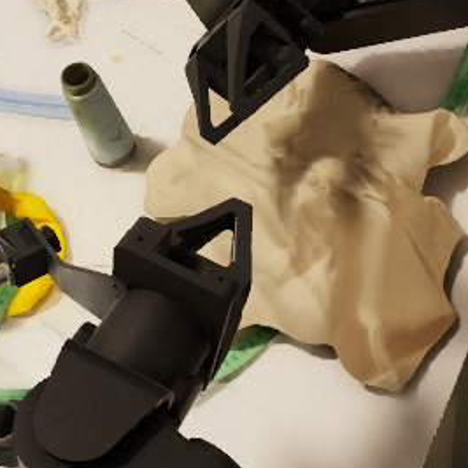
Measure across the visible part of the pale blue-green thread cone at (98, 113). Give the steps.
Actual size ≈ 4.1 cm
Edges: (77, 124), (116, 105)
Size in pixels = √((116 − 77)² + (124 − 105)²) = 43 px
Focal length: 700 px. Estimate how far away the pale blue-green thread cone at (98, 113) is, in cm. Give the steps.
Distance from the camera = focal length × actual size ÷ size in pixels = 700 × 4.1 ÷ 43 = 66.7 cm
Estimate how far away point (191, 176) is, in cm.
64.6
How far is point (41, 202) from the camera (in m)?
0.71
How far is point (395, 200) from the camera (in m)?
0.61
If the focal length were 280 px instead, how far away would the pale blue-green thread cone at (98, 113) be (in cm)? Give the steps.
Distance from the camera = focal length × actual size ÷ size in pixels = 280 × 4.1 ÷ 43 = 26.7 cm
